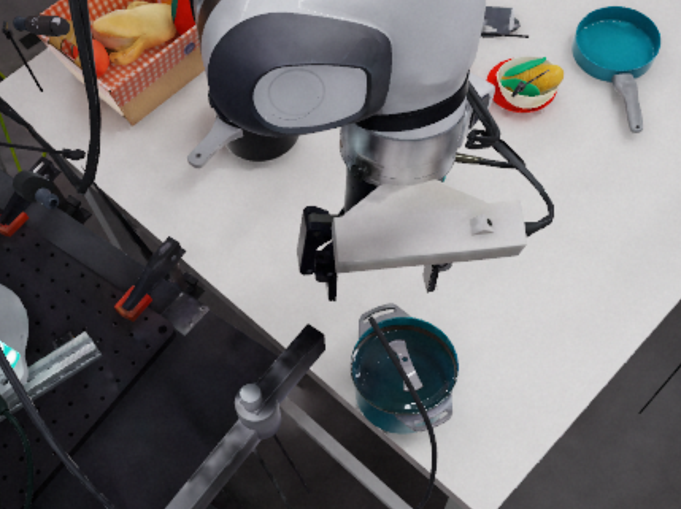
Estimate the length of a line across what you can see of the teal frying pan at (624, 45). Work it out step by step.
Physical size ≈ 9.6 cm
Opposite edges: (573, 57), (644, 73)
Size in the image = √((644 − 573)² + (73 − 57)²) = 73 px
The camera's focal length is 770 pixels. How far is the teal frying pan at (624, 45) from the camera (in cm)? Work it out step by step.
Distance = focal length × physical size / size in the image = 770 × 9.6 / 73 = 101.3 cm
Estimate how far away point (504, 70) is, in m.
1.027
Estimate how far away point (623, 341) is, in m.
0.891
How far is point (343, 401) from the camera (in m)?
0.893
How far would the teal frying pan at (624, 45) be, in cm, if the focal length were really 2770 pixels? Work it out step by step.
Distance = focal length × physical size / size in the image = 2770 × 9.6 / 73 = 364.3 cm
